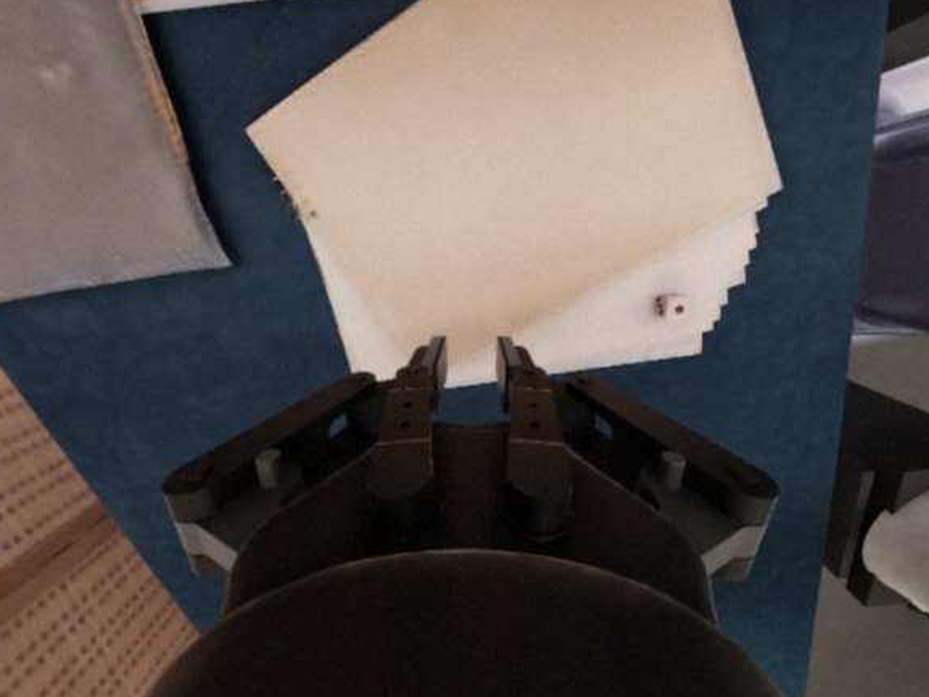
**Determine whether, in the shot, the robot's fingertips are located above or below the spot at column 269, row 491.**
above

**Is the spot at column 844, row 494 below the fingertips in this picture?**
yes

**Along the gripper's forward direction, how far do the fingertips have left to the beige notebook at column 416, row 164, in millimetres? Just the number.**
93

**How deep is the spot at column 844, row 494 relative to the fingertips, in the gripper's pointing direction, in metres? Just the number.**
0.103

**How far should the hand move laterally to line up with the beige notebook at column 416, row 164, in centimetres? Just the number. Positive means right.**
-3.8

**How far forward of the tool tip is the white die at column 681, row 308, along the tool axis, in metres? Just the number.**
0.076

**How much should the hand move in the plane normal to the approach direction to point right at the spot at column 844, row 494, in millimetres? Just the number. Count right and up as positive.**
[371, -194]

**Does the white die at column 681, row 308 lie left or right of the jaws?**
right

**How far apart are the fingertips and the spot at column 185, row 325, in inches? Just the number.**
10.0

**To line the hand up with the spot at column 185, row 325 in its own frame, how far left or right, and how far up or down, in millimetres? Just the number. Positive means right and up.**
[-234, -16]

